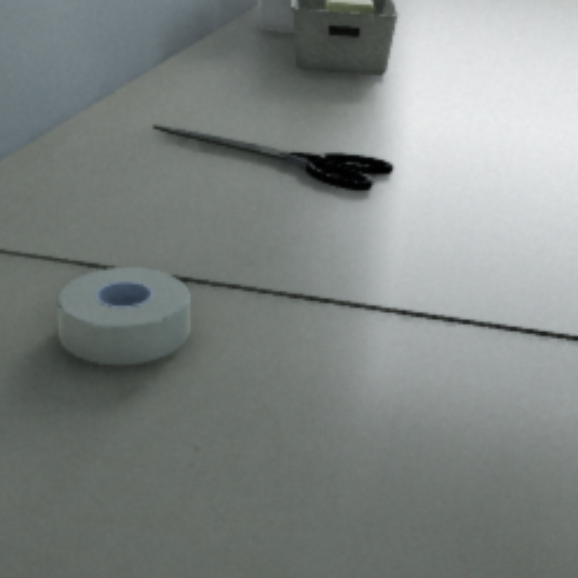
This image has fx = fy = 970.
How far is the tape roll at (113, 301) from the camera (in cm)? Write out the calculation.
Real size ≈ 7.2 cm
Opposite edges: (59, 316), (190, 316)
Apparent size = 190 - 59 = 131 px
Depth = focal length * real size / apparent size = 970 * 7.2 / 131 = 53.3 cm
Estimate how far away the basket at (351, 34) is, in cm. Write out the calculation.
Real size ≈ 11.7 cm
Opposite edges: (294, 25), (394, 32)
Apparent size = sqrt((394 - 294)^2 + (32 - 25)^2) = 100 px
Depth = focal length * real size / apparent size = 970 * 11.7 / 100 = 113.5 cm
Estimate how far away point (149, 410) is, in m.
0.50
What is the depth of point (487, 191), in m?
0.83
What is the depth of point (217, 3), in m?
1.30
